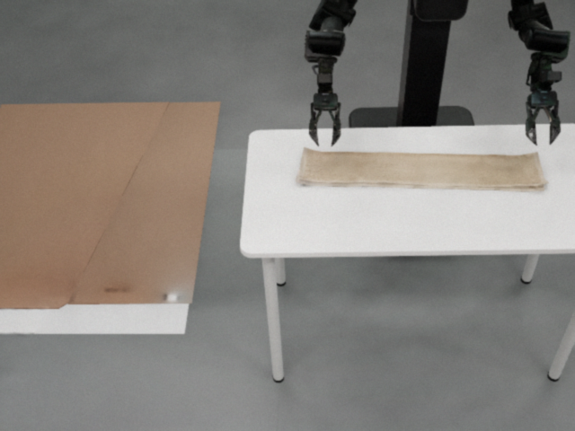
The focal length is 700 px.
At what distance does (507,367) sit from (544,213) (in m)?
0.794

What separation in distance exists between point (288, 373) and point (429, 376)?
539 millimetres

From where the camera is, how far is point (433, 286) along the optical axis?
2962 millimetres

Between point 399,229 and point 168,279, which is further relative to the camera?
point 168,279

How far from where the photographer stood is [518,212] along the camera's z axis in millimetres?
2161

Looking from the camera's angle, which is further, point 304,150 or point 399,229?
point 304,150

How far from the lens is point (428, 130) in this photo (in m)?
2.462

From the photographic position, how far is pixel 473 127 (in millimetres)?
2463

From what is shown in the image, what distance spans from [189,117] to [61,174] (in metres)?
0.747

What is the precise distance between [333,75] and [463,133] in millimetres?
1720

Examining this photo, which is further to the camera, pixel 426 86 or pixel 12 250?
pixel 12 250

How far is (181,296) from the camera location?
2.963 metres

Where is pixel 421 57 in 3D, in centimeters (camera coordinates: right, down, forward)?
(53.5, -62.8, 278.2)

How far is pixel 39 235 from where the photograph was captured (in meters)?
3.232

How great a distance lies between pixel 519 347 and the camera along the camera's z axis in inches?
108.01

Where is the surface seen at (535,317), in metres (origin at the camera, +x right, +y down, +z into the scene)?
(1.009, 0.414, 2.838)

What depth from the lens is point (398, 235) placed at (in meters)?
2.110
